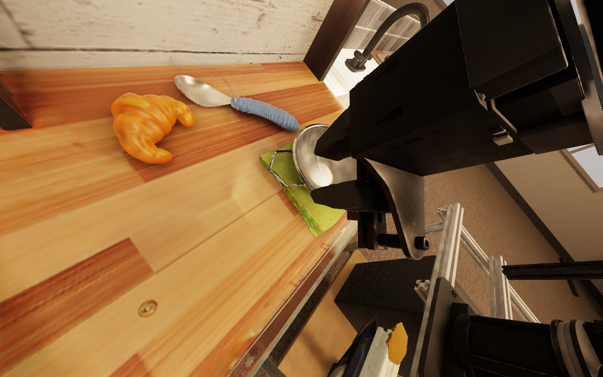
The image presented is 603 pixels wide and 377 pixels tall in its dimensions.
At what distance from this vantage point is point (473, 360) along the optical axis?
0.168 meters

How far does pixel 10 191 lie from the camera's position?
9.9 centimetres

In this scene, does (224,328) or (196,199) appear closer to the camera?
(224,328)

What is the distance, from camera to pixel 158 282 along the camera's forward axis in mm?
113

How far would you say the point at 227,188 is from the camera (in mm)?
158

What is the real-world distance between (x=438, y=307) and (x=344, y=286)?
1.244 ft

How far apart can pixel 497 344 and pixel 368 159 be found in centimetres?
23.9

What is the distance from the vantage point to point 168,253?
0.396 ft

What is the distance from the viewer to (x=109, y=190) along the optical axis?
119mm

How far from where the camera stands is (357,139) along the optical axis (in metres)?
0.062

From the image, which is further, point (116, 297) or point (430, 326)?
point (430, 326)

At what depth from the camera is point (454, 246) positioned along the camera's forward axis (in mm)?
316

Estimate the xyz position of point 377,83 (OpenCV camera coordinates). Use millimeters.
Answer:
(24, -33, 57)

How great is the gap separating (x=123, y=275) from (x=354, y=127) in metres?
0.150

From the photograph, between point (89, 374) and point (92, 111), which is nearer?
point (89, 374)

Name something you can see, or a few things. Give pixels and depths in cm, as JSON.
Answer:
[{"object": "orange toy croissant", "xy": [149, 115], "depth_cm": 12.7}]

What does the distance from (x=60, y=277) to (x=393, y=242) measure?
0.170 meters

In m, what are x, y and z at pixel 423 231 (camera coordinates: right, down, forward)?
(0.052, 0.018, 0.077)
